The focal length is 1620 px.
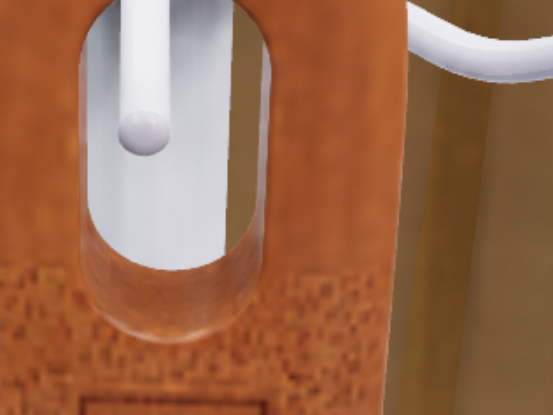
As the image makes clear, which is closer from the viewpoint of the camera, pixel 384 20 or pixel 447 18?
pixel 384 20

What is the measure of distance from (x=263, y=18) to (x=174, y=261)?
90mm

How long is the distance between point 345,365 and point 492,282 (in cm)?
198.4

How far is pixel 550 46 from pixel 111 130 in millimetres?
48

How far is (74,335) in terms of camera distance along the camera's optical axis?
9.0 centimetres

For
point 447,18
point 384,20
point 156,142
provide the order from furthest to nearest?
point 447,18, point 156,142, point 384,20

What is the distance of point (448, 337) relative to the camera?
2.060 meters

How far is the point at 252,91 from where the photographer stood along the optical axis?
1.999 metres

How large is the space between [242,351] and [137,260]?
0.081 m

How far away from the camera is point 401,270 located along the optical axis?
2.045 m

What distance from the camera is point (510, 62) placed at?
5.53 inches

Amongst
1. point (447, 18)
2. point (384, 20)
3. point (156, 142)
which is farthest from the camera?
point (447, 18)

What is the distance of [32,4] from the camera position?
0.270 feet

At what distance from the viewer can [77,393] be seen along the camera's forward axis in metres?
0.091

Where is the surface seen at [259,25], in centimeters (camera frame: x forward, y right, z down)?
(8.3, -0.1, -0.9)

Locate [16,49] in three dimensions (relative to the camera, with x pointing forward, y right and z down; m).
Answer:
(0.083, -0.013, -0.008)

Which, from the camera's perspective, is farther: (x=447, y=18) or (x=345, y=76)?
(x=447, y=18)

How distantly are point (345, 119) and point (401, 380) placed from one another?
1.998 metres

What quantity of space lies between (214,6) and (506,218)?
190.4cm

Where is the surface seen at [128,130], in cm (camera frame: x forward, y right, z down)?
(11.4, -1.0, -0.5)

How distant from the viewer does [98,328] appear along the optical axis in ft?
0.293

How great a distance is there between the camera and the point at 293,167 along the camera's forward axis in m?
0.086
